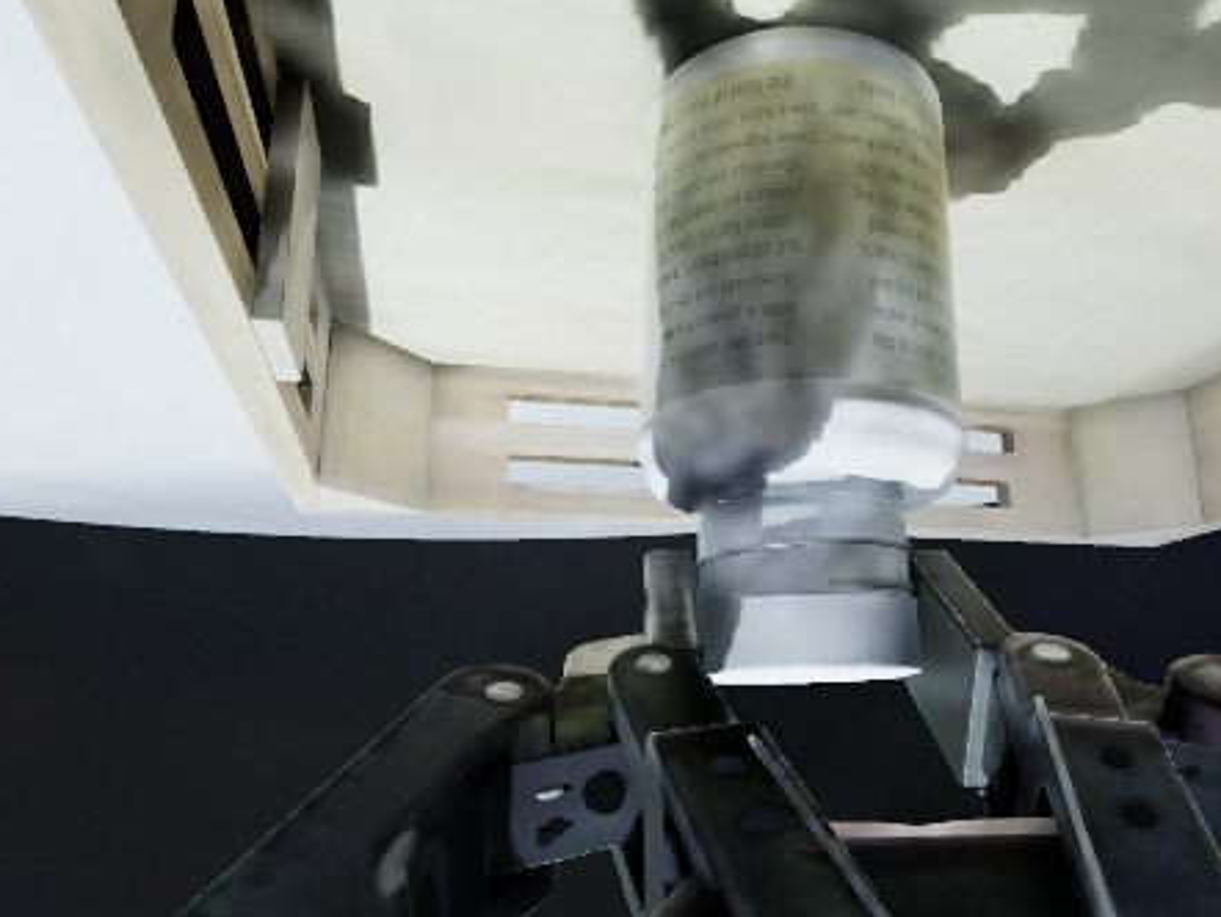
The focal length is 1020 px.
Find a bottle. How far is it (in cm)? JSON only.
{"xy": [796, 310], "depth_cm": 15.3}
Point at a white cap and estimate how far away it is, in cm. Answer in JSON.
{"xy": [774, 636], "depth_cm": 14.8}
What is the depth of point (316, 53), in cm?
17.6
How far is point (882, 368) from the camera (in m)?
0.153
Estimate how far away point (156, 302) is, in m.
0.281
